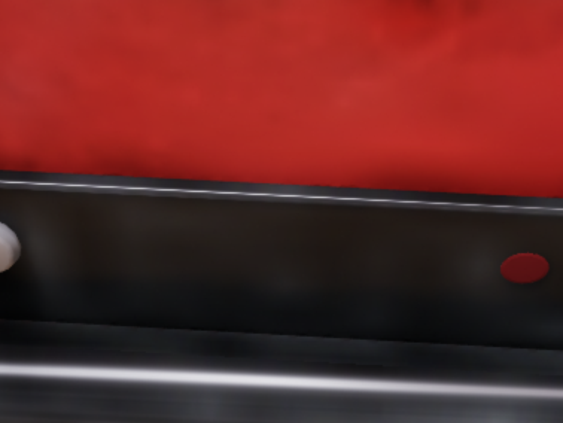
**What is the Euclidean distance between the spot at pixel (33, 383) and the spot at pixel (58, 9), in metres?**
0.035 m

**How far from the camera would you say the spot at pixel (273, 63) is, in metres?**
0.097 m

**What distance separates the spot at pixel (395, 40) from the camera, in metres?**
0.095 m

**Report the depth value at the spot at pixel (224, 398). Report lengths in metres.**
0.113 m

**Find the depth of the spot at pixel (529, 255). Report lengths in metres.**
0.108 m

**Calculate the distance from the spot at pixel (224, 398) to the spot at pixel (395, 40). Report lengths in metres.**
0.036 m

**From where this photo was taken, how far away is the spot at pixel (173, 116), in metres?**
0.101 m

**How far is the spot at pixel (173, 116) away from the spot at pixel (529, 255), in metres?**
0.031 m

